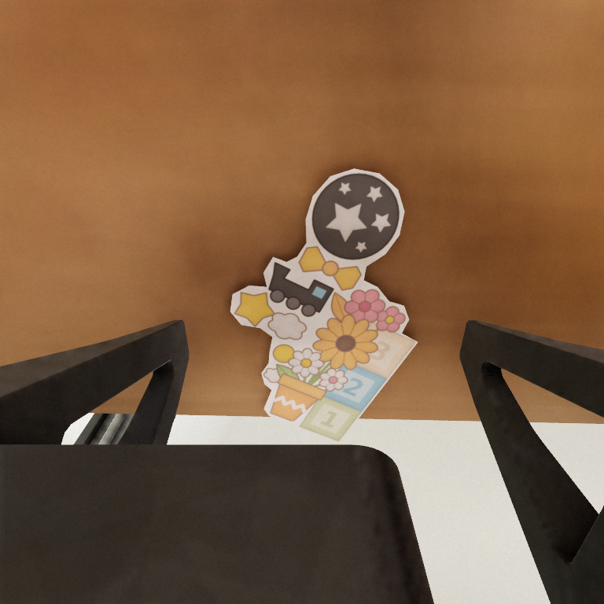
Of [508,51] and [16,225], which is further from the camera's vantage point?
[16,225]

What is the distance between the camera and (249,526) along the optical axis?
1.37 inches

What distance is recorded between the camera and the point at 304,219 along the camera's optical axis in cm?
13.0

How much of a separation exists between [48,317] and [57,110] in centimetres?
7.5

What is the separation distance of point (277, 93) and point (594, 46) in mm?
91

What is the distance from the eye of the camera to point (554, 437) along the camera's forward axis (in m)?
1.43

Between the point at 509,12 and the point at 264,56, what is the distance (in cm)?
6.8

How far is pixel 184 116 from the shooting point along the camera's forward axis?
11.6 centimetres

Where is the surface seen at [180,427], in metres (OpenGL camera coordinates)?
(-0.442, -0.456, -1.392)

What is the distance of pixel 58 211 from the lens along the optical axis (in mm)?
129

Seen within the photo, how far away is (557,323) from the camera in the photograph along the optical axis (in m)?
0.15

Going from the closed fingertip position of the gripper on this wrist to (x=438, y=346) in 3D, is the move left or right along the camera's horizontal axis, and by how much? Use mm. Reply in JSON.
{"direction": "right", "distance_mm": 48}

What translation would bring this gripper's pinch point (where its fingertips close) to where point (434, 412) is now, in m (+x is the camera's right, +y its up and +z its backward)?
(0.052, -0.038, -0.047)

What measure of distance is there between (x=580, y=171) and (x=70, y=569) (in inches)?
6.16

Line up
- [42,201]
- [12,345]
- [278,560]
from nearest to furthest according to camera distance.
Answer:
[278,560] → [42,201] → [12,345]

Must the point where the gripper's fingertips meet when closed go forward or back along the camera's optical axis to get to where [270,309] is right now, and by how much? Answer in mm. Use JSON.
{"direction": "forward", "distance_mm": 20}

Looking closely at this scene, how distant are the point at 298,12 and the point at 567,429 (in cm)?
171.5

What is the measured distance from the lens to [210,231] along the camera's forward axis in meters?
0.13

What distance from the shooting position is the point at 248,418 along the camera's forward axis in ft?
4.50

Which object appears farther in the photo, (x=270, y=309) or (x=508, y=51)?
(x=270, y=309)

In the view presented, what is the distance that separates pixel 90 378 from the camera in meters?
0.07

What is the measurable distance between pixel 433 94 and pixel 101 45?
3.78 inches

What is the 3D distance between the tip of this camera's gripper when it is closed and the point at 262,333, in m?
0.04

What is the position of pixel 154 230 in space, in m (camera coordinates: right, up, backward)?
(-0.051, 0.025, -0.132)

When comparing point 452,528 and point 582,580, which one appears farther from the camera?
point 452,528

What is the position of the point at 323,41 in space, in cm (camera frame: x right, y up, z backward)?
(0.6, 7.3, -10.7)

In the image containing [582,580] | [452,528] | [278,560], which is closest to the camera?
[278,560]
